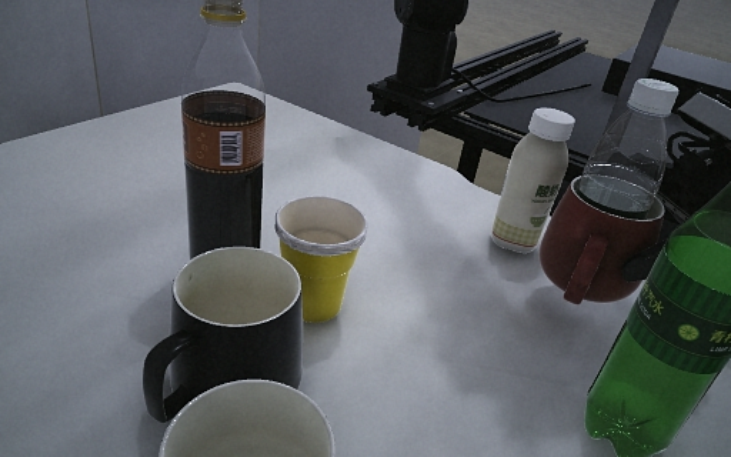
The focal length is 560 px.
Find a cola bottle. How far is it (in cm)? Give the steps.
Position in the image: (229, 187)
Edge pixels: (182, 129), (265, 129)
Size in the image = 265 - 182 = 83 px
Physical size: about 6.0 cm
Depth = focal length * physical size / size in the image = 560 * 6.0 / 83 = 40.5 cm
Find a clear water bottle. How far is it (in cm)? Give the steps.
Position in the image: (620, 176)
Edge pixels: (609, 213), (645, 106)
Size in the image = sqrt((645 - 609)^2 + (213 - 106)^2) = 113 px
Physical size: about 8.6 cm
Depth = focal length * physical size / size in the image = 560 * 8.6 / 113 = 42.6 cm
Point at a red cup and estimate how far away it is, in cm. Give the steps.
Position in the image: (604, 244)
Edge pixels: (545, 231), (631, 255)
Size in the image = sqrt((631 - 545)^2 + (255 - 231)^2) = 89 px
Physical size: about 7.6 cm
Depth = focal length * physical size / size in the image = 560 * 7.6 / 89 = 47.8 cm
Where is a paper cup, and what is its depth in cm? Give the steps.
Position in the image: (296, 222)
Edge pixels: (275, 223), (367, 223)
Size in the image = 367 - 275 = 92 px
Physical size: about 7.3 cm
Depth = focal length * physical size / size in the image = 560 * 7.3 / 92 = 44.4 cm
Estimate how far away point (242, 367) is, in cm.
34.5
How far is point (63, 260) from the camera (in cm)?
49.7
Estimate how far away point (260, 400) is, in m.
0.308
